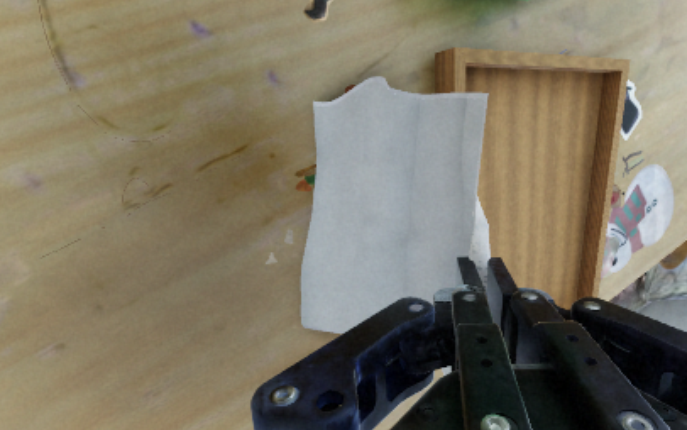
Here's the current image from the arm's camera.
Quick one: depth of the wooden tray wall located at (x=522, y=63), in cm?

23.0 cm

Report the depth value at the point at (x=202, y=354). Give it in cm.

24.7 cm

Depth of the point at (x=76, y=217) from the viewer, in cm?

21.6 cm

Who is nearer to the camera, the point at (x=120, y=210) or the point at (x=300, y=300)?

The point at (x=120, y=210)

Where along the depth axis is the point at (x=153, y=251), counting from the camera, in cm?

22.7 cm

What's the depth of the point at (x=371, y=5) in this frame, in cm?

22.4 cm

